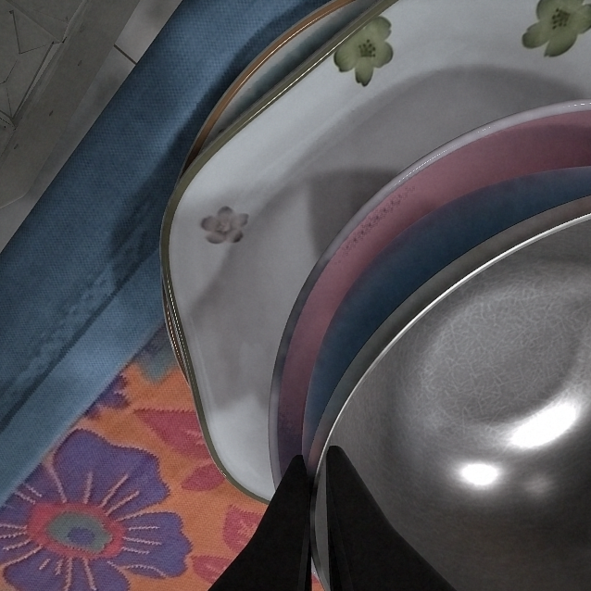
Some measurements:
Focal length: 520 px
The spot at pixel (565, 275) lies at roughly 0.14 m from the camera.
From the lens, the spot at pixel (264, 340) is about 0.19 m away.
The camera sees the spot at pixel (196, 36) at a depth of 0.18 m.
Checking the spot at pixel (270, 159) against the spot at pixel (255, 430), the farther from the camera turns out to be the spot at pixel (255, 430).
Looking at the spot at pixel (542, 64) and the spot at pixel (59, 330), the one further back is the spot at pixel (59, 330).
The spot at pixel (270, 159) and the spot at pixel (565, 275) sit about 0.09 m from each other.
